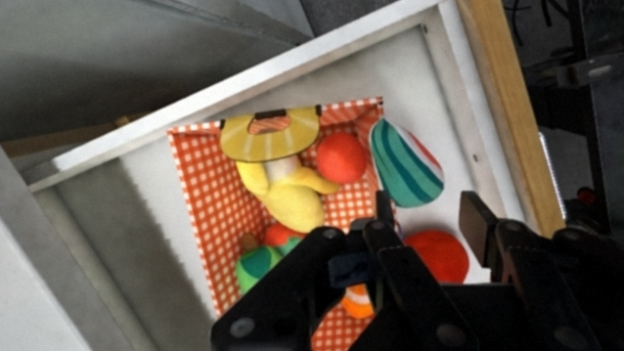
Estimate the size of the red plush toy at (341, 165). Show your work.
Physical size ~ 5.1 cm
Edge pixels: (341, 132), (341, 183)
Apparent size = 183 - 132 = 51 px
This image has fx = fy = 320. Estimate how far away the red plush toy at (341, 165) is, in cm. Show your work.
Depth = focal length * physical size / apparent size = 320 * 5.1 / 51 = 32.0 cm
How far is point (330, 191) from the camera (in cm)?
34.6
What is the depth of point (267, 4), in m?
0.544
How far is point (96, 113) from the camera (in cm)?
68.1
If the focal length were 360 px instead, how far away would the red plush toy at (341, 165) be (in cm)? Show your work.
Depth = focal length * physical size / apparent size = 360 * 5.1 / 51 = 36.0 cm
